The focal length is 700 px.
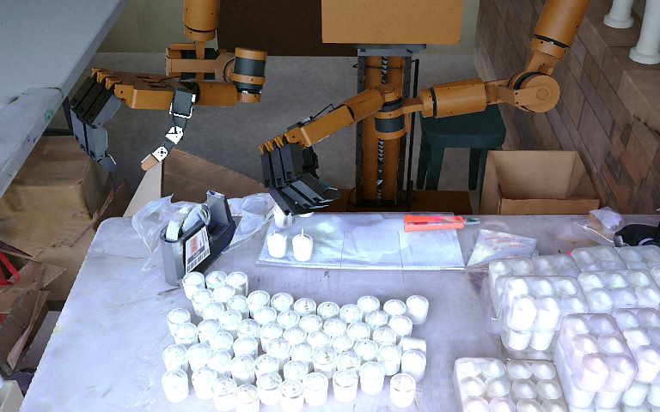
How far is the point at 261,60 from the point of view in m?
1.453

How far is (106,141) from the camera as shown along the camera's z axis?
1.268m

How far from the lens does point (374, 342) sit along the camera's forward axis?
1132 mm

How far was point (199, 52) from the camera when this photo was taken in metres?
1.680

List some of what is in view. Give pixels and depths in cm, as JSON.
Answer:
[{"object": "clear plastic bag", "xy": [360, 252], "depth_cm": 135.3}, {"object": "candle pack", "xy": [551, 294], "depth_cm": 106.7}, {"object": "black tape dispenser", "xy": [194, 233], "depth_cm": 127.7}]

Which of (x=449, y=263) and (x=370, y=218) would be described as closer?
(x=449, y=263)

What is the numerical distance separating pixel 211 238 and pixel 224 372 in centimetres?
31.0

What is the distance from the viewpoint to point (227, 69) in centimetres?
153.7

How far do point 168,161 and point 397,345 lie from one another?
917 mm

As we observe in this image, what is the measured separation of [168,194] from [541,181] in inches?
41.68

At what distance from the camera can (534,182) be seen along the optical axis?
2048mm

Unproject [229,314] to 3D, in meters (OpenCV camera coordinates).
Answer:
(-0.167, 0.181, 1.176)

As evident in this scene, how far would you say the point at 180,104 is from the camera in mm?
1292

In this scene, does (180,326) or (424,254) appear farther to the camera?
(424,254)

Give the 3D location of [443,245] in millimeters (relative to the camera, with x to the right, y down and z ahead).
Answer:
(222, 78, 1377)

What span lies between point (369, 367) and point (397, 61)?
0.998m

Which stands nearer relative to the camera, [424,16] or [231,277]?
[231,277]

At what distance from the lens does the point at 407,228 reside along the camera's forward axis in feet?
4.626
